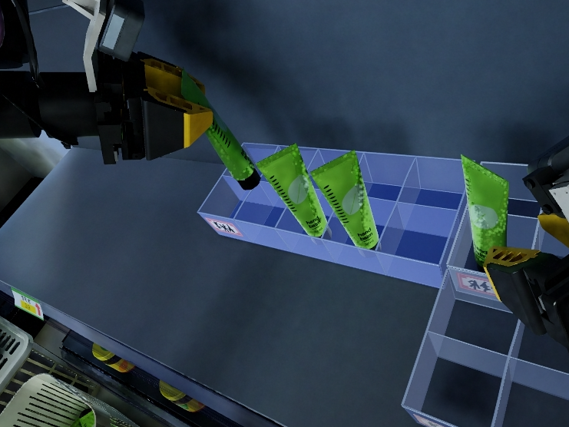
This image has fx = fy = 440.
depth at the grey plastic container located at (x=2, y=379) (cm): 87.3
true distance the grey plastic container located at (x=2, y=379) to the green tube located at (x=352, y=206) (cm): 83.8
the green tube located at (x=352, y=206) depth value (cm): 43.4
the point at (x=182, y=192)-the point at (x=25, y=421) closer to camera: point at (x=182, y=192)
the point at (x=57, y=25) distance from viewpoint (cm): 60.4
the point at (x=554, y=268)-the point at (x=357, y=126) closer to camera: point at (x=554, y=268)
